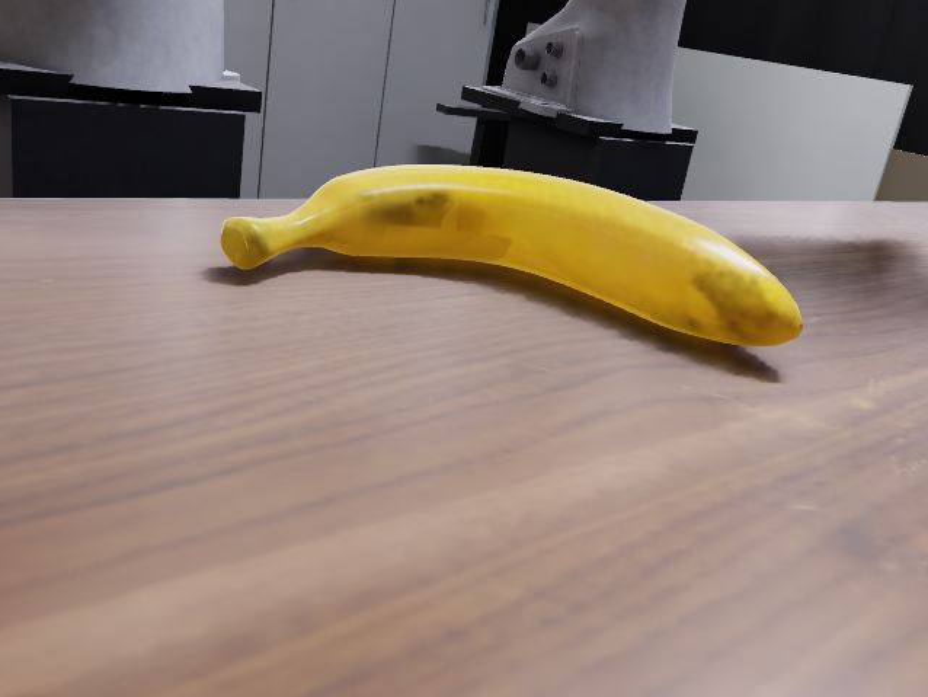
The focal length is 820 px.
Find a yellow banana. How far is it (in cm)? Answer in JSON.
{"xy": [527, 210], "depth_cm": 27.2}
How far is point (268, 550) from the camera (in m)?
0.127
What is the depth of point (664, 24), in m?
0.798
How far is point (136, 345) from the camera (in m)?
0.187
